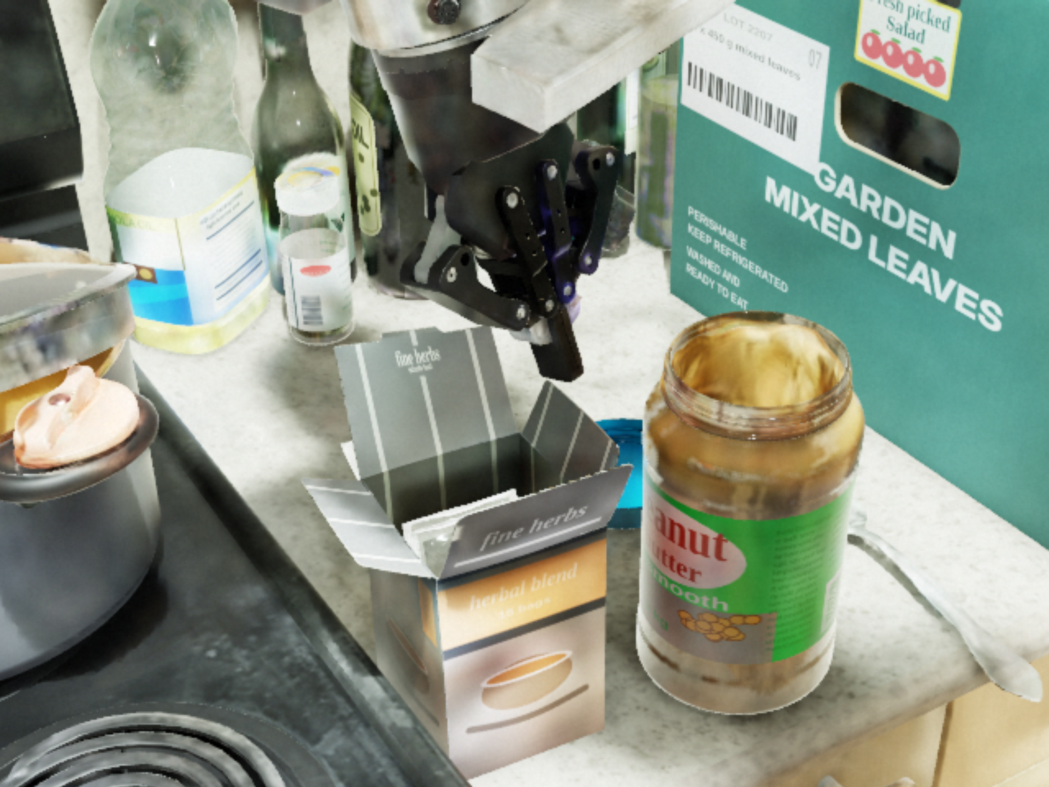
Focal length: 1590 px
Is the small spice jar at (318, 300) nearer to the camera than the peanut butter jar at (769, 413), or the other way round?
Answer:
the peanut butter jar
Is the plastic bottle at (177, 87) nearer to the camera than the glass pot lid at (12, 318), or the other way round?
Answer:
the glass pot lid
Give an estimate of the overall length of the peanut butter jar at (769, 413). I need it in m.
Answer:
around 0.199 meters
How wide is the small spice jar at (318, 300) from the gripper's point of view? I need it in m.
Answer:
around 0.046 meters
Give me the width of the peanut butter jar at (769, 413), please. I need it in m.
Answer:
around 0.098 meters
